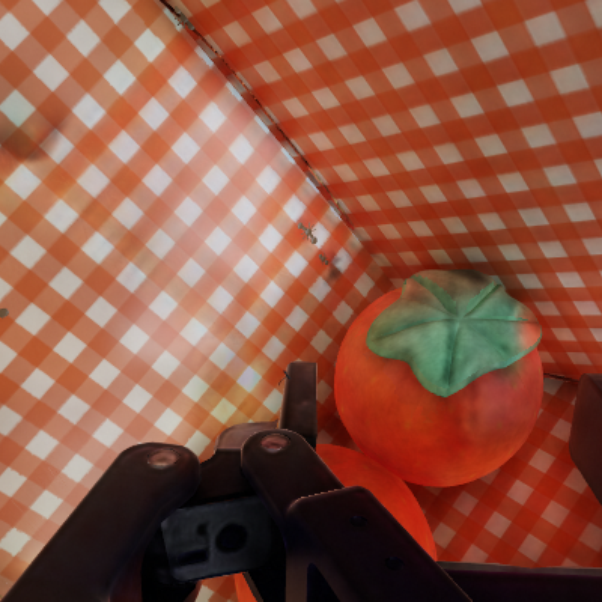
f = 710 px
Q1. I need to line up with the spot at x=208, y=289. How far sideways? Reply in plain English.
A1. Laterally, the spot at x=208, y=289 lies away from the gripper tips by 5.8 centimetres to the left.

Q2. I need to line up with the spot at x=140, y=92. How far sideways? Reply in plain English.
A2. Laterally, the spot at x=140, y=92 lies away from the gripper tips by 7.0 centimetres to the left.

Q3. I need to line up with the spot at x=193, y=337. How far sideways? Reply in plain English.
A3. Laterally, the spot at x=193, y=337 lies away from the gripper tips by 6.1 centimetres to the left.

Q4. How far must the end effector move forward until its tips are level with the spot at x=140, y=92? Reply in plain English.
A4. Along where the gripper points, the separation between its tips and the spot at x=140, y=92 is 0.7 centimetres.

